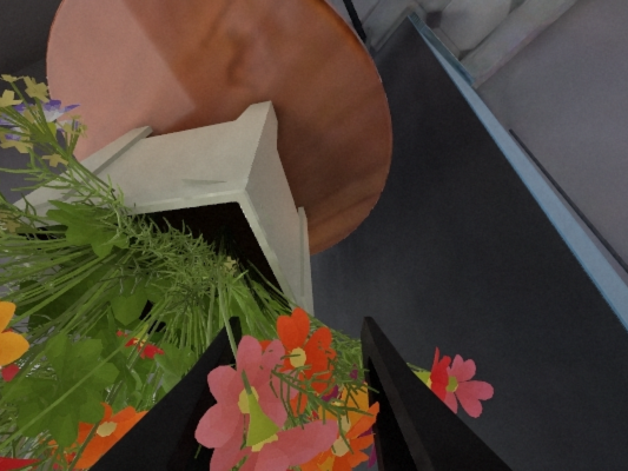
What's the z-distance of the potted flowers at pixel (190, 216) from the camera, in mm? Maybe 197 mm.
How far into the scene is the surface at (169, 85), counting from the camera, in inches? It's about 8.9 in away.
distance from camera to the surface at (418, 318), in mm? The camera is 305 mm from the surface at (418, 318).
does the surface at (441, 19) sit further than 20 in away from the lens Yes.
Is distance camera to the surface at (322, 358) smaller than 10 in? Yes.
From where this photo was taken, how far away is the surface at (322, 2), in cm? Around 18.5 cm.
